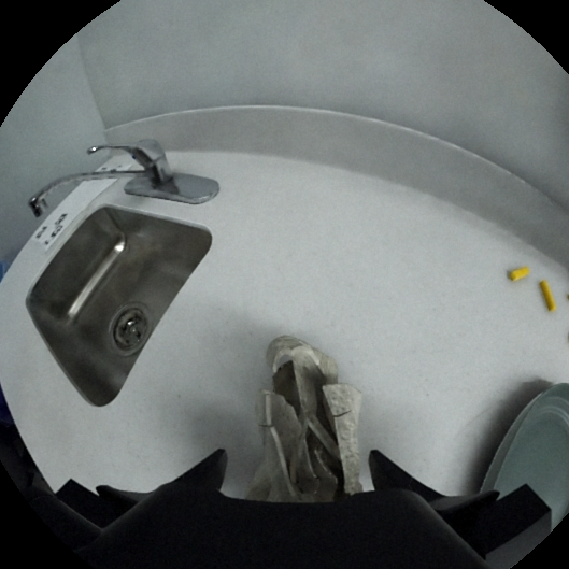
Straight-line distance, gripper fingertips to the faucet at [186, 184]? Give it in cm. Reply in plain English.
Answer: Close to 38.7 cm.
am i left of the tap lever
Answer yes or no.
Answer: no
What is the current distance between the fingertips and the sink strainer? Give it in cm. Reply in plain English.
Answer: Around 42.2 cm to the sink strainer.
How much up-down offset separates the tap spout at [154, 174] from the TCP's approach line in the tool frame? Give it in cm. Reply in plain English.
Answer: You need 27.4 cm up.
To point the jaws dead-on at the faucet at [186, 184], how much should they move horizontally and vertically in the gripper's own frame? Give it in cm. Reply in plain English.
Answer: Move the gripper 18.2 cm left and 25.2 cm up.
